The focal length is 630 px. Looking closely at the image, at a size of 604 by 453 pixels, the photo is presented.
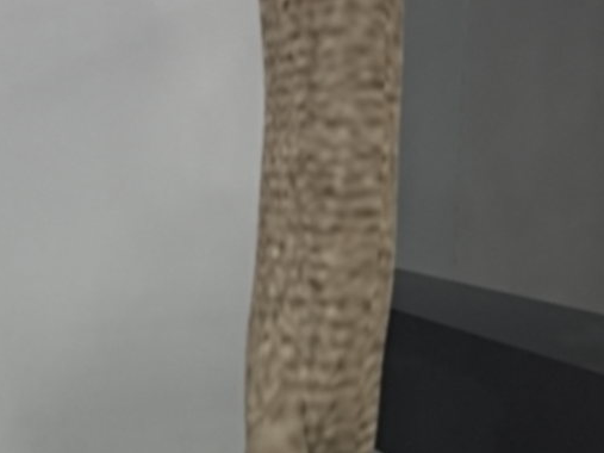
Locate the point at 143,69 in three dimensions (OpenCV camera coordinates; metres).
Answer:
(-0.045, -0.044, 0.184)

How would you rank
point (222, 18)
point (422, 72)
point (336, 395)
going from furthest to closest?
point (422, 72) > point (222, 18) > point (336, 395)

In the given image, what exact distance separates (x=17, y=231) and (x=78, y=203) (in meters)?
0.02

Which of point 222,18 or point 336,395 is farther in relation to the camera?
point 222,18

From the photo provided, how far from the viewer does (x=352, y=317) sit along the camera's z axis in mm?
91

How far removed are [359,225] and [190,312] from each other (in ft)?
0.38

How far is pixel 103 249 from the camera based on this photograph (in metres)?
0.18

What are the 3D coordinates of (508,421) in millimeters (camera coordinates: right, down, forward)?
(146, 139, 438)

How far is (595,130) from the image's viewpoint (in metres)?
1.64

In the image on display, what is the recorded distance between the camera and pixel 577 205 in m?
1.64

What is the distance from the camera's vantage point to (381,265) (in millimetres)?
94

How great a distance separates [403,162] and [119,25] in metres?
1.16

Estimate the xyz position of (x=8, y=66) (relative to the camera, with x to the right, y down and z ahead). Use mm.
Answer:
(-76, -41, 166)

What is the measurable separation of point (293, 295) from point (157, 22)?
121mm

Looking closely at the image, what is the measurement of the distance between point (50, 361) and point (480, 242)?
4.478 feet

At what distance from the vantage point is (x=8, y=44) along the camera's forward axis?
16.6 centimetres

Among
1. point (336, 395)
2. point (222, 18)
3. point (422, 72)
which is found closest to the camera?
point (336, 395)

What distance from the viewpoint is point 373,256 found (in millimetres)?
93

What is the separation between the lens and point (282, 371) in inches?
3.49

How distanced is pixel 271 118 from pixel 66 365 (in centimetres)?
11.4

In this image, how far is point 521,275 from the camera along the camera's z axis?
1.54 metres

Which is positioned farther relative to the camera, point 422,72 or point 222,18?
point 422,72
